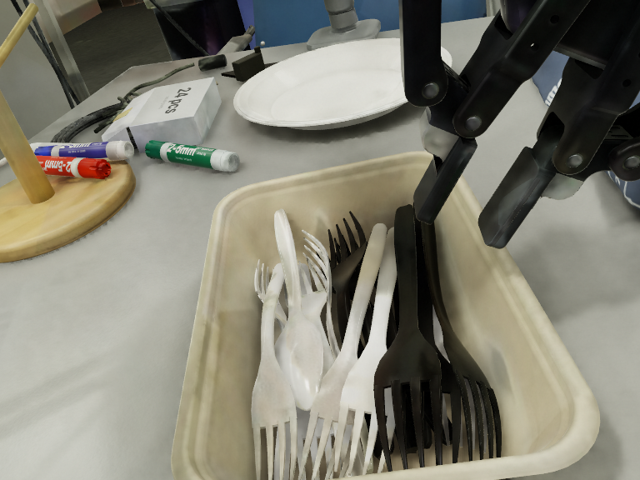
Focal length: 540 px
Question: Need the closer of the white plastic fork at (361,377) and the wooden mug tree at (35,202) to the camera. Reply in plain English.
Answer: The white plastic fork at (361,377) and the wooden mug tree at (35,202) differ in depth, and the closer of them is the white plastic fork.

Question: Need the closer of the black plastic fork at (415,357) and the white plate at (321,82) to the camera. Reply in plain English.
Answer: The black plastic fork at (415,357) and the white plate at (321,82) differ in depth, and the closer of them is the black plastic fork.

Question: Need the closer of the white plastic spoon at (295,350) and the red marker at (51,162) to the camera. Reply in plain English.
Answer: The white plastic spoon at (295,350) and the red marker at (51,162) differ in depth, and the closer of them is the white plastic spoon.

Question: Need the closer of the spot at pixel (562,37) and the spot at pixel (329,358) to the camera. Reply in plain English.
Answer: The spot at pixel (562,37) and the spot at pixel (329,358) differ in depth, and the closer of them is the spot at pixel (562,37).

